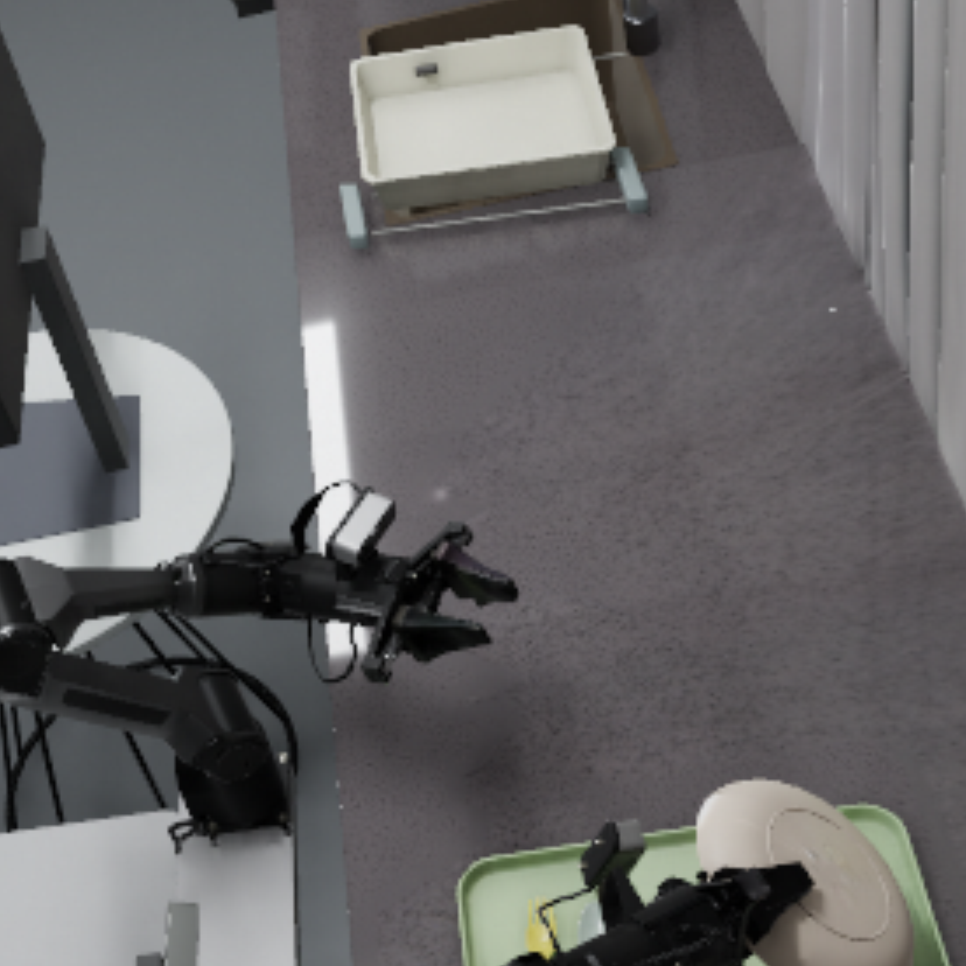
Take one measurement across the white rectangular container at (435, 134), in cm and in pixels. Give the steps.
True size ≈ 30.9 cm
Edges: (361, 147), (608, 118)
Size in pixels = √((608 - 361)² + (147 - 118)²) = 249 px
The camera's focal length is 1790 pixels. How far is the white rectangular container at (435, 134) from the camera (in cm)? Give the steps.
Depth = focal length × true size / size in pixels = 1790 × 30.9 / 249 = 222.1 cm
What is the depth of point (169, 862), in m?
1.753
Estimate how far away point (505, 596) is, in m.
1.456
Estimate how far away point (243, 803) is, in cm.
171.7
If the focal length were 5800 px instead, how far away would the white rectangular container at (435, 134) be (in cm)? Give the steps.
Depth = focal length × true size / size in pixels = 5800 × 30.9 / 249 = 719.8 cm
